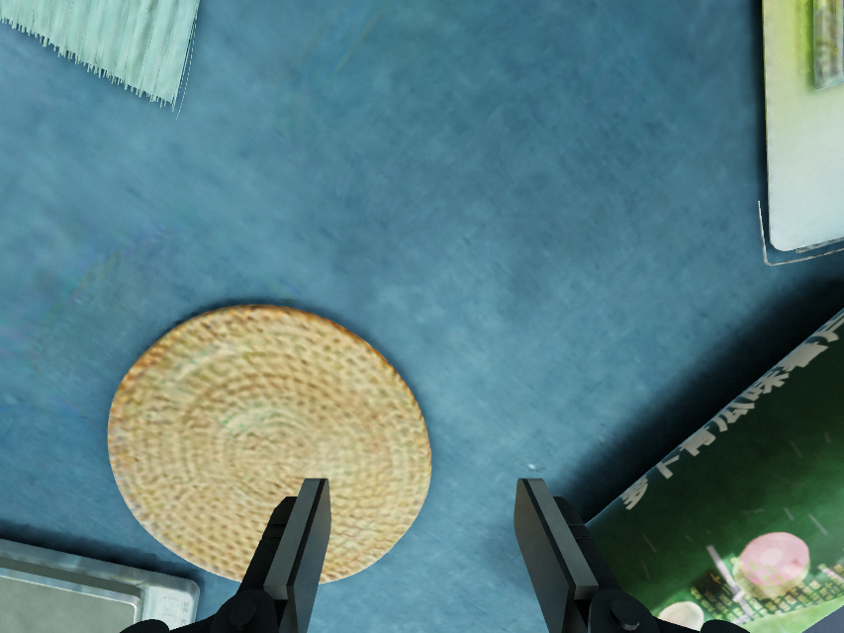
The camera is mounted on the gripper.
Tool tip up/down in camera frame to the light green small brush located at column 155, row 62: up
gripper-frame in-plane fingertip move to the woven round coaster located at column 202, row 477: 4.2 inches left, then 1.6 inches down
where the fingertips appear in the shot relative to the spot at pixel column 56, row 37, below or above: below
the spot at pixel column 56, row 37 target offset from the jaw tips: 5.4 inches left, then 6.0 inches up, then 2.7 inches forward
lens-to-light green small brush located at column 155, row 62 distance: 5.7 inches
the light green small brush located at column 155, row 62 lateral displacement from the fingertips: 4.0 inches left
